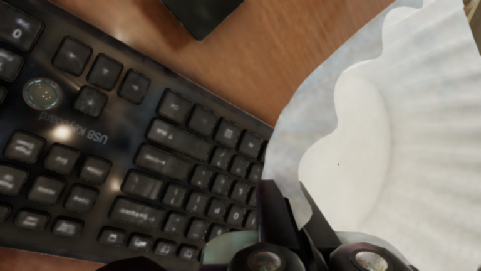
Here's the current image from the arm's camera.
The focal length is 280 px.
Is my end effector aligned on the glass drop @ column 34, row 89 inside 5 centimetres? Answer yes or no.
No
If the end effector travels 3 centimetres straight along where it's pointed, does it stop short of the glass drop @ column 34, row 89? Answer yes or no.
Yes
